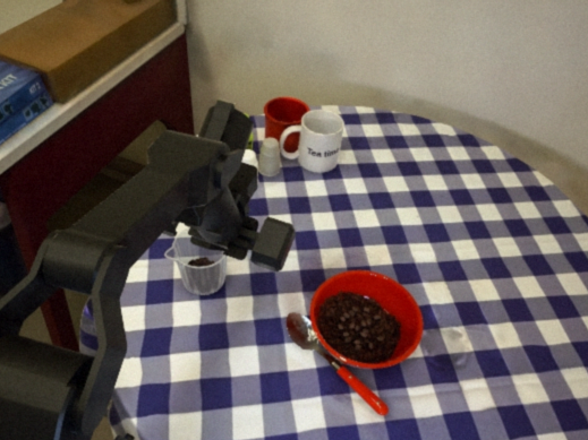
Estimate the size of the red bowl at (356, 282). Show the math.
Actual span ≈ 16.2 cm
Opposite edges: (310, 319), (422, 319)
Span in the image = 422 - 310 = 112 px
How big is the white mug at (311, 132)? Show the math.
Actual span ≈ 11.7 cm
Opposite edges: (305, 168), (316, 109)
Span in the image = sqrt((316 - 305)^2 + (168 - 109)^2) = 60 px
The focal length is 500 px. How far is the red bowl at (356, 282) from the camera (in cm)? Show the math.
Distance = focal length * actual span / span in the image = 500 * 16.2 / 112 = 72.3 cm
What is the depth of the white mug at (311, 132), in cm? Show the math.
Distance = focal length * actual span / span in the image = 500 * 11.7 / 60 = 97.5 cm
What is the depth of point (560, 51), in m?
1.079
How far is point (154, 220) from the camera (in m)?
0.392
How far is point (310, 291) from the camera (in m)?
0.808
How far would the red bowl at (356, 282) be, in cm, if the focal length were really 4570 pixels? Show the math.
Distance = focal length * actual span / span in the image = 4570 * 16.2 / 112 = 661.0 cm
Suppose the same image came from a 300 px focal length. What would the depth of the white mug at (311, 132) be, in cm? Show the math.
Distance = focal length * actual span / span in the image = 300 * 11.7 / 60 = 58.5 cm
